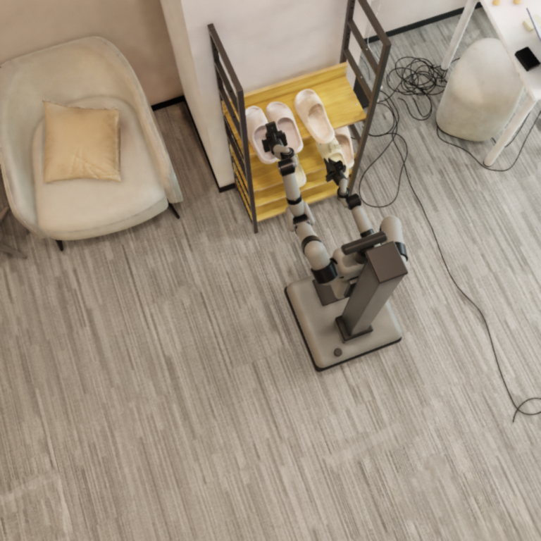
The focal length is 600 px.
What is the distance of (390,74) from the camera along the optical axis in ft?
12.269

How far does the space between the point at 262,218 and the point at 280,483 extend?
140.1 centimetres

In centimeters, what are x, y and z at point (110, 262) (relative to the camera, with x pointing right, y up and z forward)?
(-90.2, 4.6, 338.3)

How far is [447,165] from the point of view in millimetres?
3545

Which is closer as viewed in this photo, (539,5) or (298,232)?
(298,232)

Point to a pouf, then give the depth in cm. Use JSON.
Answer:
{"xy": [469, 85], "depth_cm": 324.3}

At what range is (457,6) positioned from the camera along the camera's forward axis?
3.800 metres

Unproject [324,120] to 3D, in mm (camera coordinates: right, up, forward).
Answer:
(237, 662, 2644)

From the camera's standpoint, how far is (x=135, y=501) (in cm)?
300.0

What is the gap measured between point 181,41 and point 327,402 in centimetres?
188.8

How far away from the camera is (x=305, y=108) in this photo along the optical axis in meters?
2.620

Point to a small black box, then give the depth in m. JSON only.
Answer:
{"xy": [528, 63], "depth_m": 2.872}

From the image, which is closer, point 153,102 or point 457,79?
point 457,79

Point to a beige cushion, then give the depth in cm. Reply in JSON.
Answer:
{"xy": [86, 146], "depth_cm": 296.7}

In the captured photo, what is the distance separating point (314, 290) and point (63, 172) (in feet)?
4.577

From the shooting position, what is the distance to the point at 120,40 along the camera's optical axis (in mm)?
3049

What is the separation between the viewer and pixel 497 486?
9.862 feet

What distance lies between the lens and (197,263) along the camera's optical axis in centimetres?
337.6

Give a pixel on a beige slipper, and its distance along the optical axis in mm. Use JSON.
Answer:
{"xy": [315, 118], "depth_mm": 2649}

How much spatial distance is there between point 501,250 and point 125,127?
2.171 meters

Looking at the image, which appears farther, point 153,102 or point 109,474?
point 153,102
